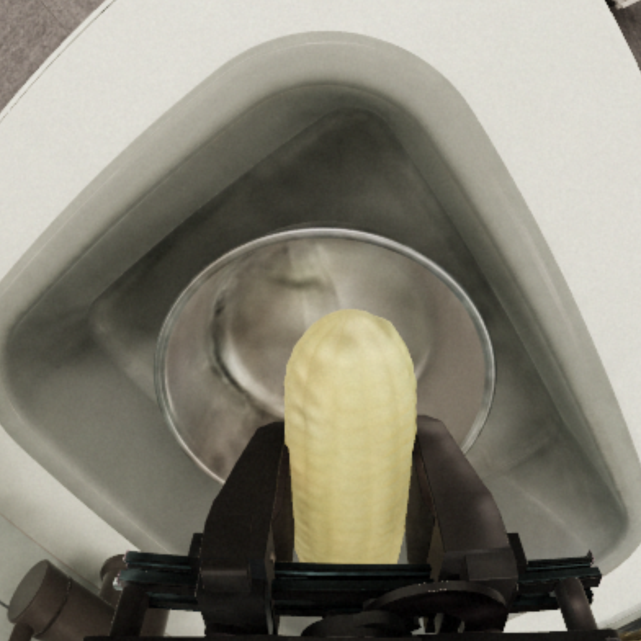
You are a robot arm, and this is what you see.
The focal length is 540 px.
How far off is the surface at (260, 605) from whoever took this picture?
Roughly 9.0 cm.

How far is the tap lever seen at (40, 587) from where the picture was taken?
Roughly 15.2 cm.

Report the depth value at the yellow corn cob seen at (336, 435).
Roughly 10.9 cm.

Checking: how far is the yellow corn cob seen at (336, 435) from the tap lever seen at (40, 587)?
Roughly 12.8 cm.

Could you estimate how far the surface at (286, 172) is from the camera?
Roughly 19.6 cm.

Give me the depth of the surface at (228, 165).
Roughly 16.5 cm.

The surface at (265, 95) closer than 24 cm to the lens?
Yep.

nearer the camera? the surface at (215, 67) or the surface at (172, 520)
The surface at (215, 67).

